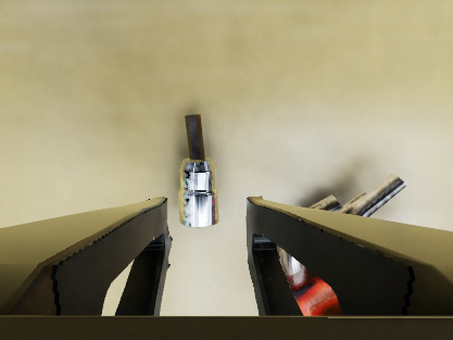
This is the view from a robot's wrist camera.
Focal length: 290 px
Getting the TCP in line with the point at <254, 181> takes 2.1 centimetres right and 0.0 centimetres up.
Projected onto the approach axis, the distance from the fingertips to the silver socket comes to 1.5 centimetres.
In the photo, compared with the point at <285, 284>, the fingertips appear higher.
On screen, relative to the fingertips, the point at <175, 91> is higher.
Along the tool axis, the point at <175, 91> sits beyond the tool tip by 3.0 centimetres.
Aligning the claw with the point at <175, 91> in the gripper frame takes 1.2 centimetres left and 3.8 centimetres up.
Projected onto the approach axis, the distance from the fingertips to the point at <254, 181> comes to 2.9 centimetres.
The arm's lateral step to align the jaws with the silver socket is 0.1 centimetres left.
